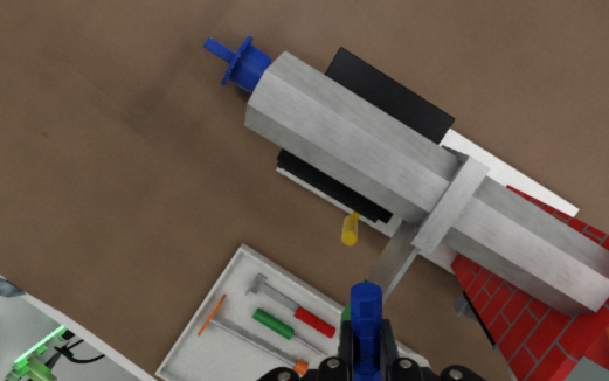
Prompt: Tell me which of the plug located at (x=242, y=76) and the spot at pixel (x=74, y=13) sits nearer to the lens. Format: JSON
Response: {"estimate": "plug located at (x=242, y=76)"}

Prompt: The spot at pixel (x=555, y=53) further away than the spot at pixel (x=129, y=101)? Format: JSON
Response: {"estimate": false}

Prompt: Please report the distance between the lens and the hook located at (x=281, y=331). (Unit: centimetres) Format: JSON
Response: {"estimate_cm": 44.5}

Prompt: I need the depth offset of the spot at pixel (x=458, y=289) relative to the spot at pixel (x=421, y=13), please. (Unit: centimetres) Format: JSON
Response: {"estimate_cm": 8.3}

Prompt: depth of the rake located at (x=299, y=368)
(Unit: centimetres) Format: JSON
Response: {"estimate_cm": 45.3}

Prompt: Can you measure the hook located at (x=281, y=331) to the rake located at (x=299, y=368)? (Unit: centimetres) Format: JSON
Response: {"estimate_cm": 6.1}

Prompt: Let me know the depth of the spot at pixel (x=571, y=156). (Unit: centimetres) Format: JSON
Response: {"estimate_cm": 32.8}

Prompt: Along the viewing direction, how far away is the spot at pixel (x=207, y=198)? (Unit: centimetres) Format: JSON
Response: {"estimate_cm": 43.4}

